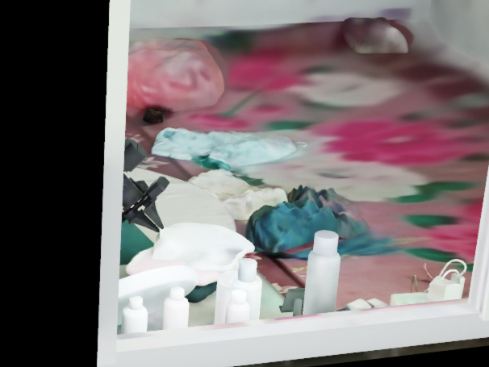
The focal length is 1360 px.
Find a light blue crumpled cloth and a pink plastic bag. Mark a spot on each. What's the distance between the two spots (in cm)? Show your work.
Light blue crumpled cloth: pixel (273, 146), depth ≈ 451.3 cm
Pink plastic bag: pixel (176, 73), depth ≈ 498.7 cm
Offset in the image plane ≈ 43.4 cm
Depth offset = 498.7 - 451.3 = 47.4 cm
Distance = √(offset in the image plane² + depth offset²) = √(43.4² + 47.4²) = 64.3 cm
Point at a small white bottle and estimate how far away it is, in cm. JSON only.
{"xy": [177, 319], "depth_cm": 288.7}
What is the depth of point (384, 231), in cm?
397.6
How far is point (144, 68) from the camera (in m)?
4.984
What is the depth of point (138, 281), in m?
2.811
